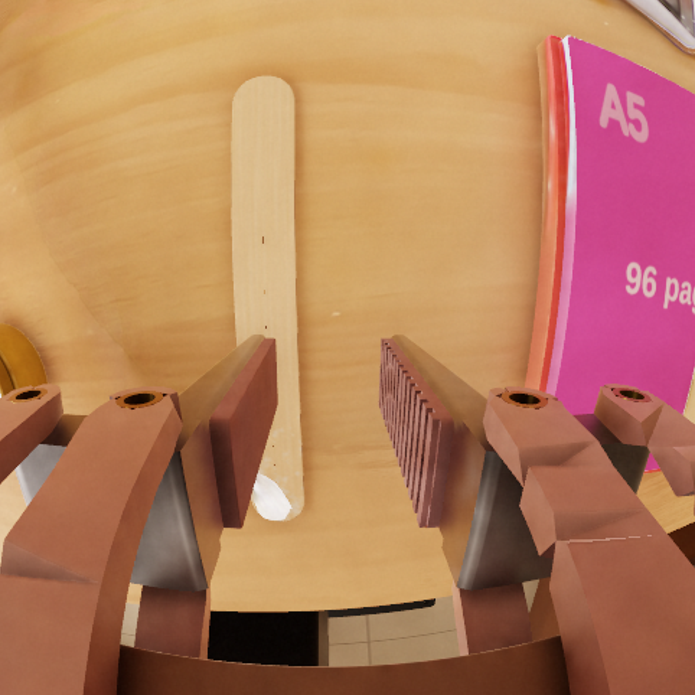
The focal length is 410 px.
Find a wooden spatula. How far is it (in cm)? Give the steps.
Location: (264, 231)
Edge pixels: (233, 300), (296, 298)
Size in pixels = sqrt((296 - 233)**2 + (300 - 298)**2) = 63 px
Actual size ~ 2.6 cm
Depth = focal length * actual size / size in pixels = 410 * 2.6 / 63 = 16.9 cm
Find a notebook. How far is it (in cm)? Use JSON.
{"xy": [551, 146], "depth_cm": 13.9}
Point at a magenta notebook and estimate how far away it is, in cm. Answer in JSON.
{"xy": [632, 139], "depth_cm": 12.5}
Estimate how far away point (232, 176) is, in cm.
14.9
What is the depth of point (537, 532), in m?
0.03
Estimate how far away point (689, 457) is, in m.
0.03
